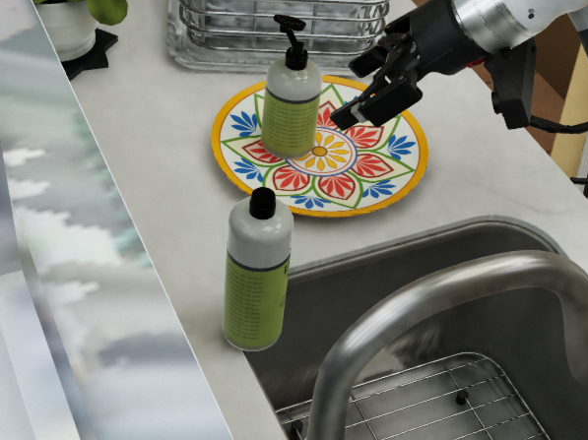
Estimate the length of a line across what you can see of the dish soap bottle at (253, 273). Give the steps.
Real size ≈ 6.0 cm
Opposite edges: (225, 271), (287, 276)
Apparent size = √((287 − 225)² + (276 − 271)²) = 62 px
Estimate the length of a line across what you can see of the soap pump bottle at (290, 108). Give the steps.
Real size ≈ 6.8 cm
Opposite edges: (263, 105), (318, 111)
Apparent size = √((318 − 263)² + (111 − 105)²) = 55 px
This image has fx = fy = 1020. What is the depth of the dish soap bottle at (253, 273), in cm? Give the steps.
Depth = focal length × real size ÷ apparent size = 1020 × 6.0 ÷ 62 = 98.7 cm
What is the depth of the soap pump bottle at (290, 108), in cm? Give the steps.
Depth = focal length × real size ÷ apparent size = 1020 × 6.8 ÷ 55 = 126.1 cm
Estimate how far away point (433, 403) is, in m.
1.358
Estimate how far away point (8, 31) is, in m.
0.852
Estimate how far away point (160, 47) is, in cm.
142.1
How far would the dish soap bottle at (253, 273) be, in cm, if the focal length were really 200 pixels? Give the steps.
Depth = focal length × real size ÷ apparent size = 200 × 6.0 ÷ 62 = 19.4 cm
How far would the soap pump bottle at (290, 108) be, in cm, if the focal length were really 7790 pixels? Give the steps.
Depth = focal length × real size ÷ apparent size = 7790 × 6.8 ÷ 55 = 963.1 cm
